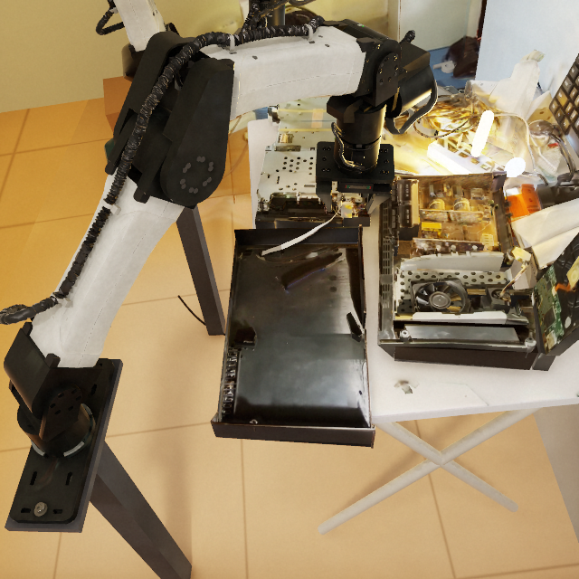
- What's the straight distance from the spot at pixel (232, 469) over to the black open case at (283, 365)? Answer in a sentence.
- I get 27.3in.
- What distance separates the black open case at (283, 365) from the camera? Tell me briefly.
- Approximately 29.2in.
- Of the two, the spot at pixel (298, 55) and the spot at pixel (384, 267), which is closest to the camera? Answer in a sentence.
- The spot at pixel (298, 55) is in front.
